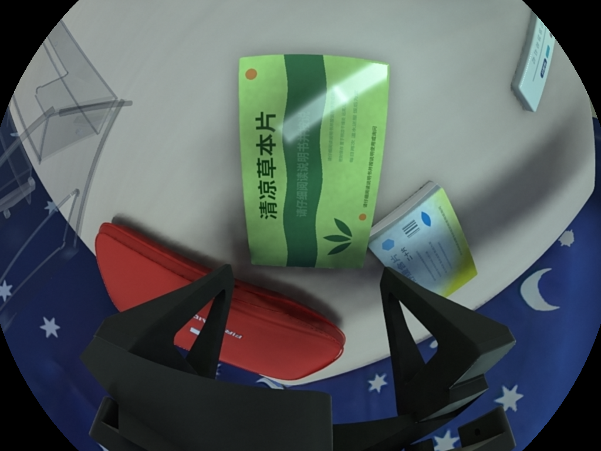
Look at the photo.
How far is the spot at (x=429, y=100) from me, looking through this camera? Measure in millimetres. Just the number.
103
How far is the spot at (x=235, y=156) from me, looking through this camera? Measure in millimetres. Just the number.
127
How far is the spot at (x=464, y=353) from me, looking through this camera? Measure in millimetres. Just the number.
42
